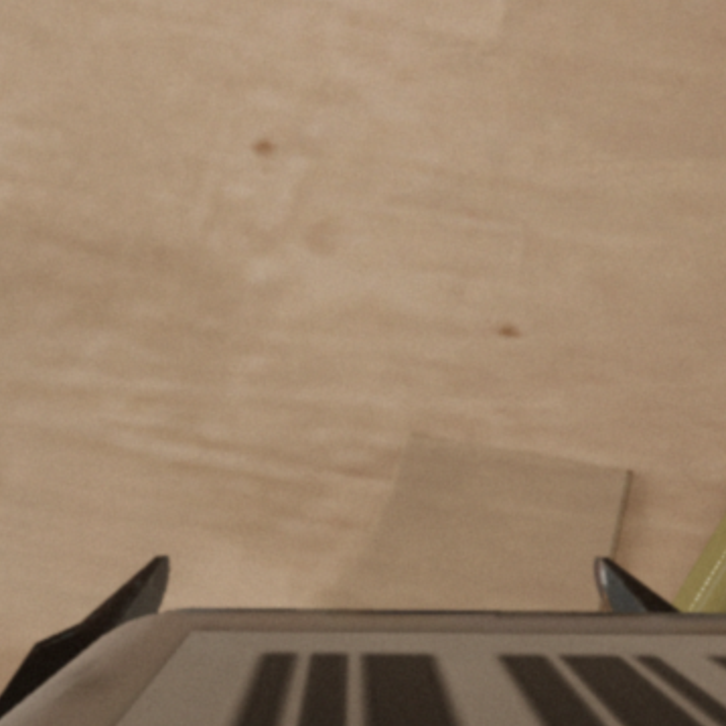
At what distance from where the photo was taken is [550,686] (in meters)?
0.021

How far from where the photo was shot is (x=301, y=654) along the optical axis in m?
0.023

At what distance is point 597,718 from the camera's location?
19 millimetres

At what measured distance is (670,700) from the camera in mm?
20

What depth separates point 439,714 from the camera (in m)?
0.019

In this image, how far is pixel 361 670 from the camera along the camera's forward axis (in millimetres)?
22

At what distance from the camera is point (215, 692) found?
0.020 metres

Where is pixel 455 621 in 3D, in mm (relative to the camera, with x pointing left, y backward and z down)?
(-4, -28, 10)

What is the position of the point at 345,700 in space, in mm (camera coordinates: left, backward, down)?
(1, -20, 9)

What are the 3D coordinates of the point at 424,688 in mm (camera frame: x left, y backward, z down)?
(-2, -21, 9)

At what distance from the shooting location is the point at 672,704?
2.0cm

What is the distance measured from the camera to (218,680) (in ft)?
0.069
